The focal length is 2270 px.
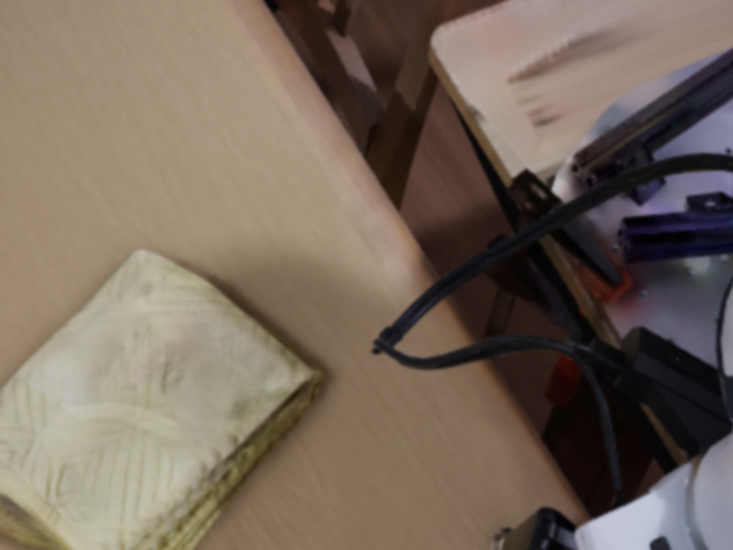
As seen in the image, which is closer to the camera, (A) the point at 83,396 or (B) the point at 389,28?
(A) the point at 83,396

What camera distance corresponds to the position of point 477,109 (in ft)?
5.50

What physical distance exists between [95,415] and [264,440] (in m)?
0.11

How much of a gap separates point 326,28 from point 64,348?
538 mm

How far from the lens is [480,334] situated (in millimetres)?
2466

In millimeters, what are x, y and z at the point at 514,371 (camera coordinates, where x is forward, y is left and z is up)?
(2447, -159, -104)

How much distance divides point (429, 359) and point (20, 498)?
13.55 inches

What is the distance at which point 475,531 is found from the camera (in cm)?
150.8

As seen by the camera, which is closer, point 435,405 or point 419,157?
point 435,405

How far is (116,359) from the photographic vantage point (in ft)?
4.93

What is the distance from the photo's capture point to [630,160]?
64.50 inches

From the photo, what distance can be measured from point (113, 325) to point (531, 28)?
1.372 ft

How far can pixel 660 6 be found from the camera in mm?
1742

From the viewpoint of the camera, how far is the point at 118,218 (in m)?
1.60

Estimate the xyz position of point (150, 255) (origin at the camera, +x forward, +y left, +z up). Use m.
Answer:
(1.558, 0.148, 0.013)

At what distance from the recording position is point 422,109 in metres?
1.87

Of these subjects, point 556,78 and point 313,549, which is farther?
point 556,78
